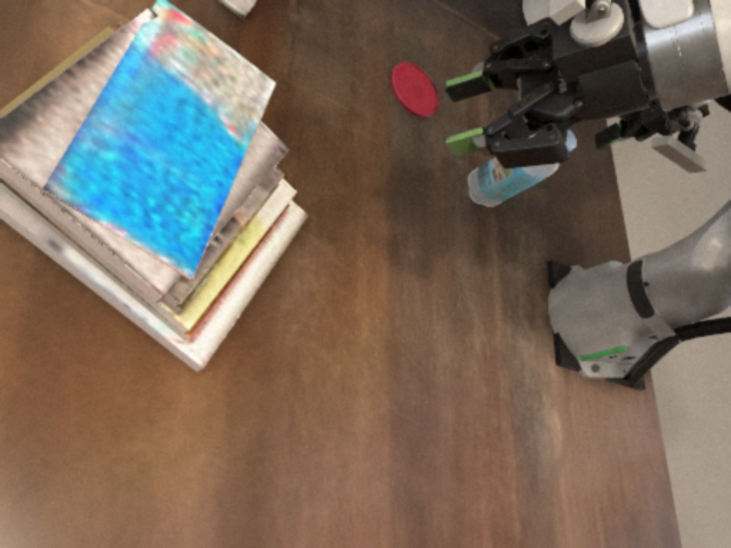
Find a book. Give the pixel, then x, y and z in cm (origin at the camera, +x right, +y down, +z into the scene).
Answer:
[33,126], at (-29.1, -13.0, 65.2)

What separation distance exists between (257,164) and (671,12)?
0.424 meters

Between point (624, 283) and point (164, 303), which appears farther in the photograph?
point (624, 283)

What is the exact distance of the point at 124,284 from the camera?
2.339 ft

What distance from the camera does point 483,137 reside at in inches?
25.31

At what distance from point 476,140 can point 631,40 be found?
0.488ft

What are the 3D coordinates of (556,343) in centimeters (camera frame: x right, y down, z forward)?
(28.5, 10.4, 111.1)

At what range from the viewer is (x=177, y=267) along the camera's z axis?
2.248 feet

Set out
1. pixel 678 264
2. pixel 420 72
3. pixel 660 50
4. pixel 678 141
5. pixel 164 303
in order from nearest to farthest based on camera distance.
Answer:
pixel 660 50 < pixel 164 303 < pixel 678 141 < pixel 678 264 < pixel 420 72

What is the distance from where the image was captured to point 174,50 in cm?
76.7

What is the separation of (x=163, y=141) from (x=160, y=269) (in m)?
0.131

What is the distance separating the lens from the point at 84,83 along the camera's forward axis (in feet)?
2.281

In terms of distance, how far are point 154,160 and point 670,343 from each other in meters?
0.727

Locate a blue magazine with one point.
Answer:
[187,100]

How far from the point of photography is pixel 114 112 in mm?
701

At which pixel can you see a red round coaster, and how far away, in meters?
(419, 92), 1.119 meters

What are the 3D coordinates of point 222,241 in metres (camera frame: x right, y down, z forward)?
(-0.145, -0.032, 0.750)

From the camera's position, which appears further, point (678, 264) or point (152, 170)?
point (678, 264)

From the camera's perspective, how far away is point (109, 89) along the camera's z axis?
0.706 m

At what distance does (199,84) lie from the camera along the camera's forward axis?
2.528 feet
